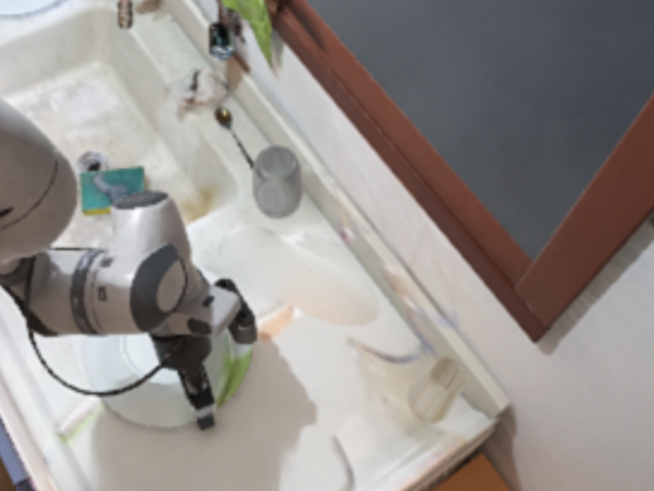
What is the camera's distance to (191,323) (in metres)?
1.057

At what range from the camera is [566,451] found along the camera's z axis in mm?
1137

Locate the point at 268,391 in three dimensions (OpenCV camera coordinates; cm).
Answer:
(-8.5, 20.5, 124.4)

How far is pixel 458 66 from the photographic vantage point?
2.918ft

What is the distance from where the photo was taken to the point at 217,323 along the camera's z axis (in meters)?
1.048

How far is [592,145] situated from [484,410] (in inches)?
22.08

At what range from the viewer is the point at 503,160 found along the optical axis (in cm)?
90.8

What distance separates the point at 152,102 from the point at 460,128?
0.745m

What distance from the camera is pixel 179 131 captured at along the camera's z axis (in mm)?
1478

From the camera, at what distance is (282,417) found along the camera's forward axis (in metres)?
1.229

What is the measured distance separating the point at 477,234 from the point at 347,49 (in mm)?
286

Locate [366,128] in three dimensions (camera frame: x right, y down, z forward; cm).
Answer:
(5.3, -15.7, 112.6)

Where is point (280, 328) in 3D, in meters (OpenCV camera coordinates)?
(-0.071, 0.121, 1.288)

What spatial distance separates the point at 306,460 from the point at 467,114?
1.810ft

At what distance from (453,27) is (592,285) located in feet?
0.996

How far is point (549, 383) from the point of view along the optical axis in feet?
3.556

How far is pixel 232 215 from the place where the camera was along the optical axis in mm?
1369
